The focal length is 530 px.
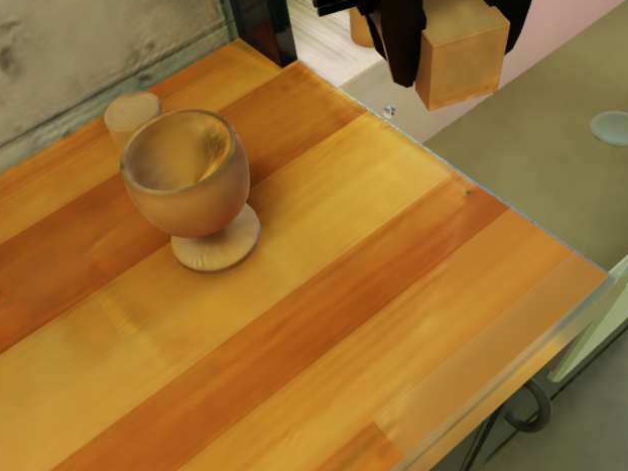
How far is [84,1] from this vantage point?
0.262m

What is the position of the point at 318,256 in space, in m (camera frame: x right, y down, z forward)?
(0.002, 0.009, 0.231)

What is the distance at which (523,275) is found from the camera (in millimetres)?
214

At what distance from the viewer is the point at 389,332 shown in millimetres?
206

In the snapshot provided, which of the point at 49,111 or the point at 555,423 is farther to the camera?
the point at 555,423

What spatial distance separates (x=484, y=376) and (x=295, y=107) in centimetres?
16.9

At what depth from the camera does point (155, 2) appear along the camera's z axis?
286mm

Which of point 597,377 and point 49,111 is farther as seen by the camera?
point 597,377

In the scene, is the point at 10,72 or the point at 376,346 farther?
the point at 10,72

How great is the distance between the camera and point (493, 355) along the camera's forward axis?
0.645ft

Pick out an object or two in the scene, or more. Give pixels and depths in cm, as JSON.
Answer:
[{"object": "wooden goblet cup", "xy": [211, 175], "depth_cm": 18.7}]

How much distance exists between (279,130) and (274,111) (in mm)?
16

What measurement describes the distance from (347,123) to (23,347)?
0.606 ft

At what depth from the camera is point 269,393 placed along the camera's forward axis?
0.646 ft

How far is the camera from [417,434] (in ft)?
0.601

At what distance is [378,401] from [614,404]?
64.0cm

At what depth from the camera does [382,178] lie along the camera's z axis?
0.252 m

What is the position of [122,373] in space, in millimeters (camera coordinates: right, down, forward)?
(-77, 55, 208)
